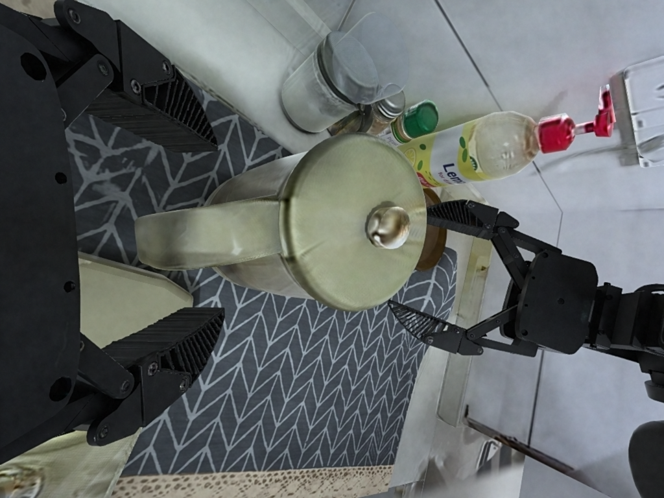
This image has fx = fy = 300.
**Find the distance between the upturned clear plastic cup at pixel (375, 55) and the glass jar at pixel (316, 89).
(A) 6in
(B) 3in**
B

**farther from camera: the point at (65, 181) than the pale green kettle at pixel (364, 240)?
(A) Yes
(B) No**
B

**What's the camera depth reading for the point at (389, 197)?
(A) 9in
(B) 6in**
A

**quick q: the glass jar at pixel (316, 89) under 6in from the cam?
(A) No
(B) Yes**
A

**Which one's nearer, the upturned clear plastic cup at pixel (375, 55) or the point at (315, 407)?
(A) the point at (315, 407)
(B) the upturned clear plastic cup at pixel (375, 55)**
B

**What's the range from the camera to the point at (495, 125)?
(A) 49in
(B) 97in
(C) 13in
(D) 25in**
C

